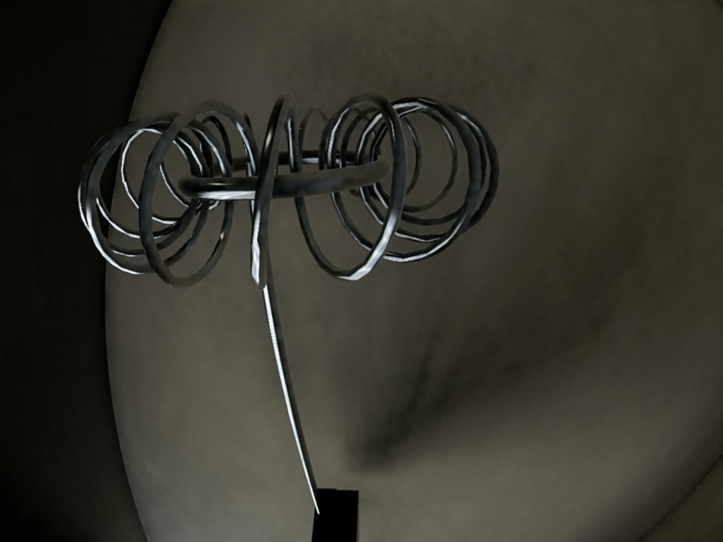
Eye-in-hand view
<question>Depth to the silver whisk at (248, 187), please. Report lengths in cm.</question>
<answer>Somewhere near 2.7 cm.</answer>
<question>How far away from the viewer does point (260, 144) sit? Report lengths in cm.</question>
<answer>Looks like 7.5 cm.</answer>
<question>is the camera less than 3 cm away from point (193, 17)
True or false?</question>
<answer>False.</answer>
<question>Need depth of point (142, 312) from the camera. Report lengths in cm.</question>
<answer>About 9.1 cm.</answer>
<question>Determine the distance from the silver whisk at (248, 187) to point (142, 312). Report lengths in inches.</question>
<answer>Around 3.6 in.</answer>
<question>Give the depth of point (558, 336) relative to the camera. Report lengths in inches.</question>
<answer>Depth: 3.6 in.</answer>
